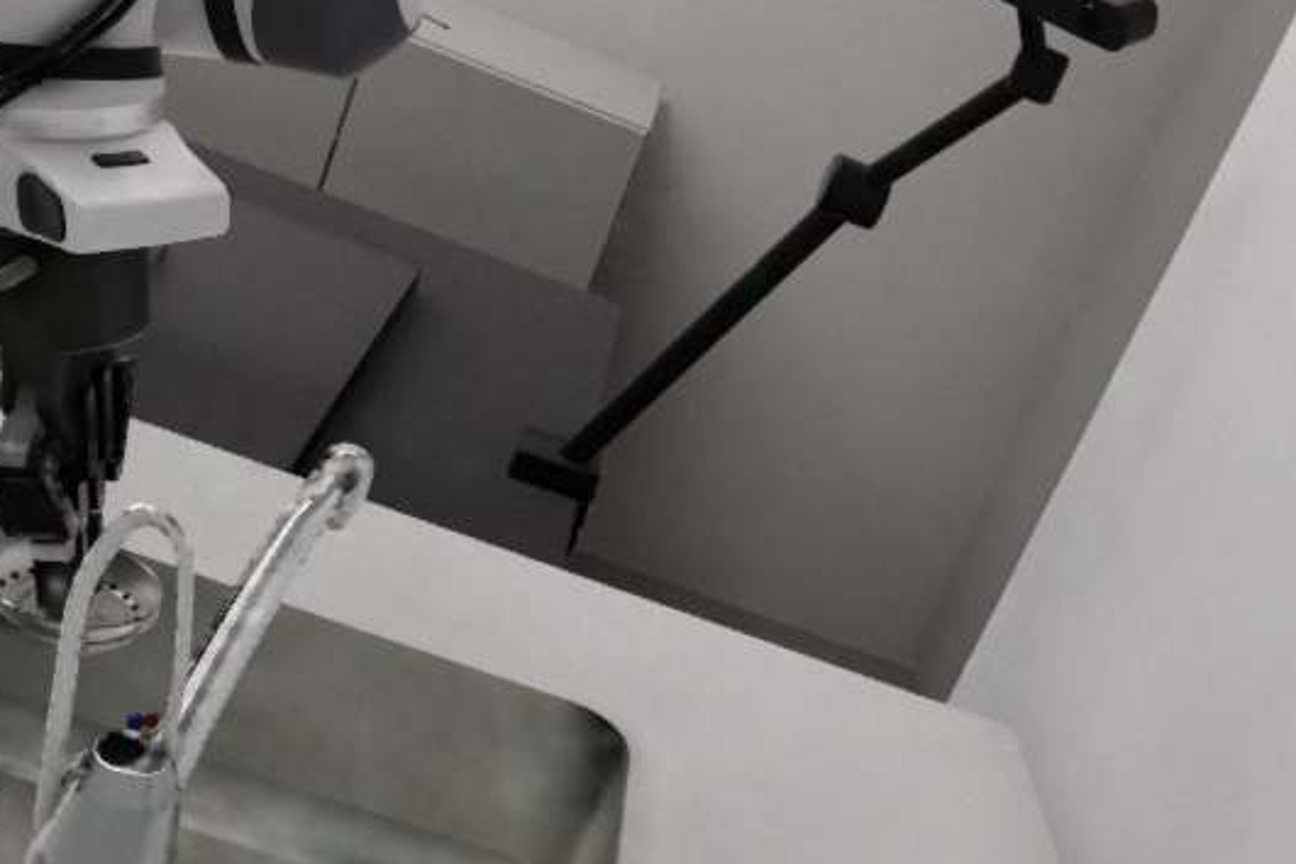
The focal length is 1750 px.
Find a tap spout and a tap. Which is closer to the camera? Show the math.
Tap spout: at (350, 479), depth ≈ 74.5 cm
Tap: at (125, 789), depth ≈ 55.4 cm
Depths: 55.4 < 74.5
Closer to the camera: tap
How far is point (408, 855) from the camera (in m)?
0.947
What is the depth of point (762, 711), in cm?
100.6
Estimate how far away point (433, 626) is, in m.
0.945
